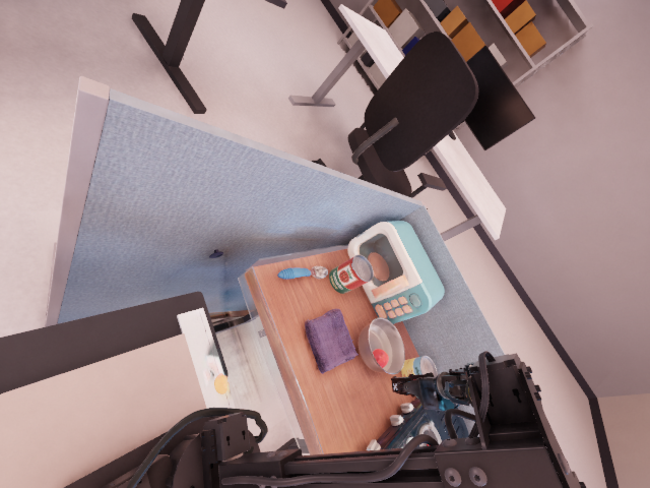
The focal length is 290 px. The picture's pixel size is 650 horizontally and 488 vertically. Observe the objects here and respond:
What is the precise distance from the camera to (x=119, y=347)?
383 mm

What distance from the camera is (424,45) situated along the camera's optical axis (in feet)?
4.40

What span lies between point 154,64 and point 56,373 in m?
1.81

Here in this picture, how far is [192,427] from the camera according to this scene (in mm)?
372

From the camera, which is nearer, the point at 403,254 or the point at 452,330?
the point at 403,254

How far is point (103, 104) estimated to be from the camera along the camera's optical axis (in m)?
0.31

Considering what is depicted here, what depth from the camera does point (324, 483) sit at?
0.22 m

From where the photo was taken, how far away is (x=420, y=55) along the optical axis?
53.40 inches

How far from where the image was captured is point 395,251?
2.242ft

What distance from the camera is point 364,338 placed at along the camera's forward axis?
63.4 cm

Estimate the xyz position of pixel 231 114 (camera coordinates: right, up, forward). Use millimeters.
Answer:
(-587, 809, 1836)

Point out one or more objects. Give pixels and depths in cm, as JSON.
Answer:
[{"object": "red tomato sauce can", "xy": [353, 275], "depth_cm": 63.8}, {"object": "silver metal bowl", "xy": [375, 339], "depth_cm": 70.0}, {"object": "purple cloth", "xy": [335, 348], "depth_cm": 58.7}, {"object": "teal toy microwave", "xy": [404, 259], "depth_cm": 66.9}, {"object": "blue handled metal spoon", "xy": [294, 272], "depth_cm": 60.4}]

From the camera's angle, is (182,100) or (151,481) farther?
(182,100)

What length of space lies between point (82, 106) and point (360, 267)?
0.53 meters

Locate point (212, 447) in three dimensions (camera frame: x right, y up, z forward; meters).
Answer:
(-0.107, -0.195, 0.281)

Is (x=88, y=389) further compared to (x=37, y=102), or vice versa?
(x=37, y=102)

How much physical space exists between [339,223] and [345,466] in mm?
549

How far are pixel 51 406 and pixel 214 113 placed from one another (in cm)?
175.3
